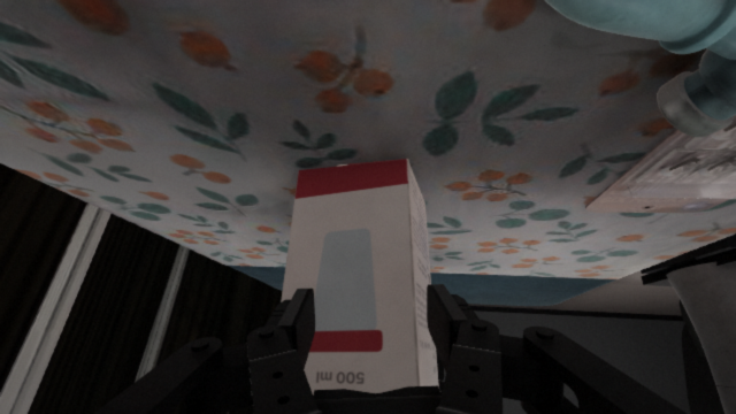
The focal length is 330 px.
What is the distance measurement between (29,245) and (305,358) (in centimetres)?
75.5

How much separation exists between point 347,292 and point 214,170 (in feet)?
0.547

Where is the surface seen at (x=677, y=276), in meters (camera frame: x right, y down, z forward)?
(0.422, 0.095, 0.450)

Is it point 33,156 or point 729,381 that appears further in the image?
point 729,381

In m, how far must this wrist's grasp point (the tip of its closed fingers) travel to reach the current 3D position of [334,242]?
0.095

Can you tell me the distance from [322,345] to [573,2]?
206mm

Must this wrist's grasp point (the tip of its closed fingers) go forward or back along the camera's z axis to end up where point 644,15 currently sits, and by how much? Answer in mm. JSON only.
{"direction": "back", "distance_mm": 41}

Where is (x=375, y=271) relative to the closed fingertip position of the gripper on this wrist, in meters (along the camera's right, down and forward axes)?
(0.004, -0.003, 0.070)

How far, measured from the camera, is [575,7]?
0.359 feet

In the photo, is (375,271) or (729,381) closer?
(375,271)

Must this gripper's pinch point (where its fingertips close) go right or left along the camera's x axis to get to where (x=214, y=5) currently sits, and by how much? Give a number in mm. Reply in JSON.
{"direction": "left", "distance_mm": 70}

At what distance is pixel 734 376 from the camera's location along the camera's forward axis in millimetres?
385

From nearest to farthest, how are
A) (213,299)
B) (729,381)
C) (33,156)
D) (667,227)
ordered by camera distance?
(33,156) < (667,227) < (729,381) < (213,299)

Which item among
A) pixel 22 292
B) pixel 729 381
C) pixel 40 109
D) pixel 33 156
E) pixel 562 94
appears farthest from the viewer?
pixel 22 292

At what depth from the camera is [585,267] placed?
0.491 m

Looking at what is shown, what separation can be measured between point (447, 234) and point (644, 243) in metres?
0.226

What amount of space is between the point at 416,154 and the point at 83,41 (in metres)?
0.204

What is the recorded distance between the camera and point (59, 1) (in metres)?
0.151

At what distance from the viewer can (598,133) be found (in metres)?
0.211

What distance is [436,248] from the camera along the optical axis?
456 millimetres

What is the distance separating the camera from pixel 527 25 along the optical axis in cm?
14.7

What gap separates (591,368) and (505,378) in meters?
0.025

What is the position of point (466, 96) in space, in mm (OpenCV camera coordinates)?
(56, -63, 189)

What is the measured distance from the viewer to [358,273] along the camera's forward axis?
8.73 inches

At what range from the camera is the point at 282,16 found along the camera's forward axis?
0.151 metres

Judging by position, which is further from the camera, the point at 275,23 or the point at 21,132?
the point at 21,132

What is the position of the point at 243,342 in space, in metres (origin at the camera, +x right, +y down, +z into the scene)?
(-0.384, 0.416, 1.015)
